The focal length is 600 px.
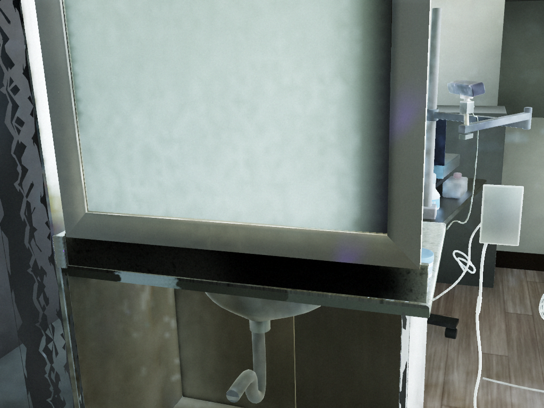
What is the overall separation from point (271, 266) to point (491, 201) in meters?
0.471

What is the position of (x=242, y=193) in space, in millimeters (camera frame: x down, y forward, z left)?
(-23, 1276, 63)

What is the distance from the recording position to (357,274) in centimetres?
124.3

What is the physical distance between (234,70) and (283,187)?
0.257m

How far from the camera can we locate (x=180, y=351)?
210.2 cm

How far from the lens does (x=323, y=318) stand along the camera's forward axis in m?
1.886

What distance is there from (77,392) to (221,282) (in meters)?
0.562

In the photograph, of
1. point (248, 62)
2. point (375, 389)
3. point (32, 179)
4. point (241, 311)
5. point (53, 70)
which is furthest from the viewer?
point (32, 179)

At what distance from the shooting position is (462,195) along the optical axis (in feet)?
7.920

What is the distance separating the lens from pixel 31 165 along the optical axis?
2708mm

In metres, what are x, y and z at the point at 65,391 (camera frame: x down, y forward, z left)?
(0.729, 2.342, 0.806)

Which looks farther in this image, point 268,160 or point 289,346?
point 289,346

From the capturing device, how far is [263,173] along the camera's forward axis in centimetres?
124.9

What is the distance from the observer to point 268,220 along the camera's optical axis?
127.4 cm

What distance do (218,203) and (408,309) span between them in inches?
17.93

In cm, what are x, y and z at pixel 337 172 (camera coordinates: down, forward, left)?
(-6.2, 119.7, -13.0)

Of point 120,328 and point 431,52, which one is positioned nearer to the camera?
point 120,328

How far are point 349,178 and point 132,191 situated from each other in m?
0.503

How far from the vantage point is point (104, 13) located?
4.151ft

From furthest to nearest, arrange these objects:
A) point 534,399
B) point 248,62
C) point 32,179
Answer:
1. point 32,179
2. point 534,399
3. point 248,62

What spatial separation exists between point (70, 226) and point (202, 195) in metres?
0.360

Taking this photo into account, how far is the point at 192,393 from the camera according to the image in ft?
7.001
